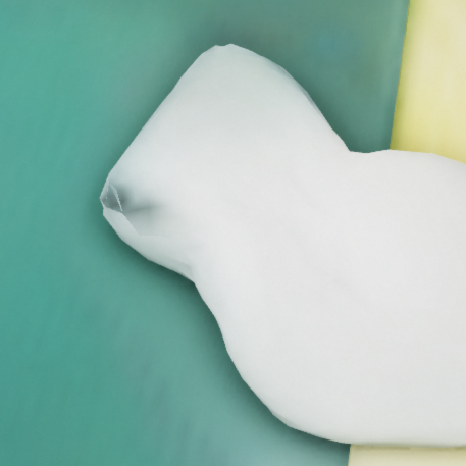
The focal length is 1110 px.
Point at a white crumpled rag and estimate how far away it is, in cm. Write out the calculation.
Location: (258, 211)
Edges: (273, 414), (411, 151)
Size in the image = sqrt((411 - 273)^2 + (414 - 151)^2) = 297 px
Real size: about 6.3 cm
Distance = focal length * real size / size in the image = 1110 * 6.3 / 297 = 23.5 cm
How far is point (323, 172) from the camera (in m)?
0.237
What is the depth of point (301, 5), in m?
0.292
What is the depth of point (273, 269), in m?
0.224
